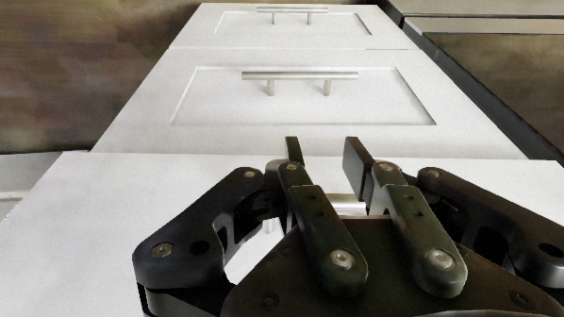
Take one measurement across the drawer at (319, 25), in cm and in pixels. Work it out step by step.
True size ≈ 44.6 cm
Opposite edges: (184, 25), (397, 26)
Apparent size = √((397 - 184)² + (26 - 25)²) = 213 px
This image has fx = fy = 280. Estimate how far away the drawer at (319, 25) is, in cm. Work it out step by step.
Depth = focal length × true size / apparent size = 280 × 44.6 / 213 = 58.6 cm
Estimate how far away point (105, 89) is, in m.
1.013
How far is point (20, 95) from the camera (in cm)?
103.1
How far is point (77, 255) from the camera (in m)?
0.179
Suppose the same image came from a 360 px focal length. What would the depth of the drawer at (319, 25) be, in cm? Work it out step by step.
Depth = focal length × true size / apparent size = 360 × 44.6 / 213 = 75.4 cm
